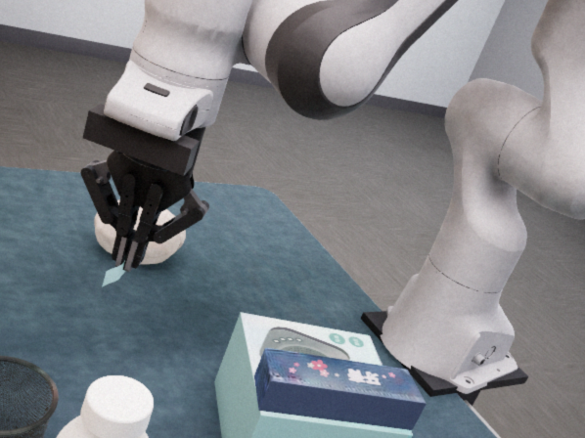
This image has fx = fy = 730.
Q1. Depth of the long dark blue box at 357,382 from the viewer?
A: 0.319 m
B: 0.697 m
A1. B

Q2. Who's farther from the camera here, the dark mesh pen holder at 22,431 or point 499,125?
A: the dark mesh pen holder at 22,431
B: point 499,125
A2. B

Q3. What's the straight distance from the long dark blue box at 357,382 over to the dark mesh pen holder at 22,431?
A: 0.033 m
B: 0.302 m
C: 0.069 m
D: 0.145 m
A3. B

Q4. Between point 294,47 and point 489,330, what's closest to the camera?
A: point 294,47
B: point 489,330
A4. A

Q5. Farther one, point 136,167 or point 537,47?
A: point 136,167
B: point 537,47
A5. B

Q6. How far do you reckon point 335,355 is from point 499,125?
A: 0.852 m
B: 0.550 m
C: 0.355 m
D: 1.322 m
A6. C

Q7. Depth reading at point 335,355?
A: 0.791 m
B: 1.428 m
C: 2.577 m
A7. A

